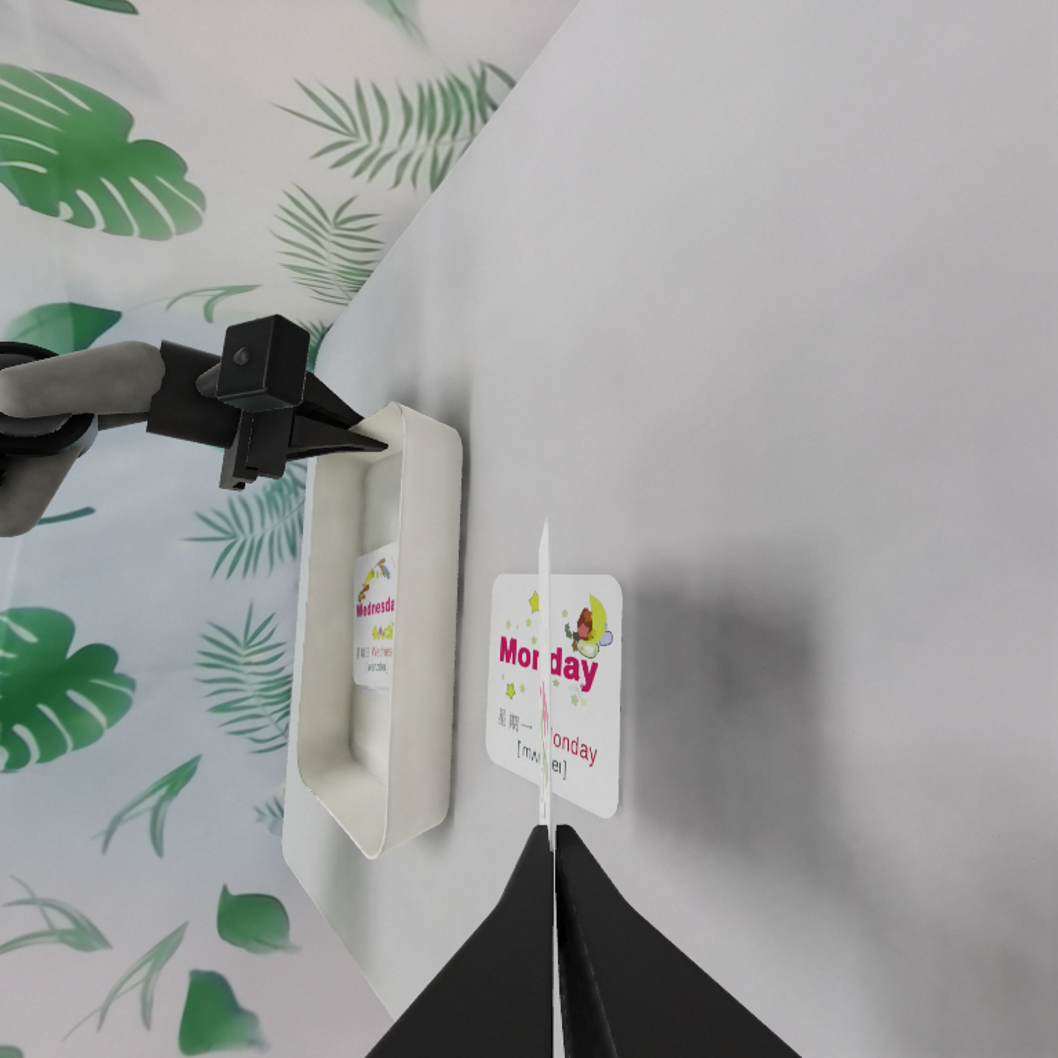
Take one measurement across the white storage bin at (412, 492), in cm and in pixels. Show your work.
Actual span ≈ 27.6 cm
Edges: (369, 859), (387, 403)
Span in the image = √((387 - 369)² + (859 - 403)²) = 456 px
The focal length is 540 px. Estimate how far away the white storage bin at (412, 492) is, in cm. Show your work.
Distance from the camera = focal length · actual span / span in the image = 540 · 27.6 / 456 = 32.7 cm
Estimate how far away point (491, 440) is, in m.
0.323
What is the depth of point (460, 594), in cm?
33.5
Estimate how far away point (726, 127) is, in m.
0.207
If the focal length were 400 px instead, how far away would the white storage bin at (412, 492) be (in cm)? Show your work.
Distance from the camera = focal length · actual span / span in the image = 400 · 27.6 / 456 = 24.2 cm
